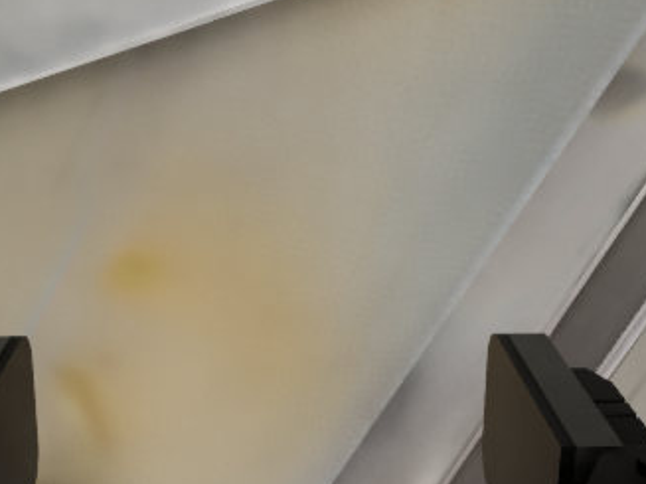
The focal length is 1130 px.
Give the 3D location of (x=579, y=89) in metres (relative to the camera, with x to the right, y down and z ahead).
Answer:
(0.049, -0.029, 0.219)

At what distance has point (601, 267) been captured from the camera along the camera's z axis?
10.29 inches

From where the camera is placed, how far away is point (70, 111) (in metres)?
0.21

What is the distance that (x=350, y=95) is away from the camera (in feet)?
0.71

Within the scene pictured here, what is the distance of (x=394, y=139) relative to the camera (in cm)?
22.1

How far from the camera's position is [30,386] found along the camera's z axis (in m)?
0.15

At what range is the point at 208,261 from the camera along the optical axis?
0.745 feet

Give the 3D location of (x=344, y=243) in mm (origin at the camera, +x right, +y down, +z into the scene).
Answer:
(4, 0, 228)

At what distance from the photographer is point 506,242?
0.26 meters

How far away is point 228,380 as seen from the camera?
237 millimetres

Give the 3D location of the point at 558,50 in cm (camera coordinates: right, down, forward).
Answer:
(4.4, -3.6, 21.6)

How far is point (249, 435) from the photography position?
24.2 centimetres
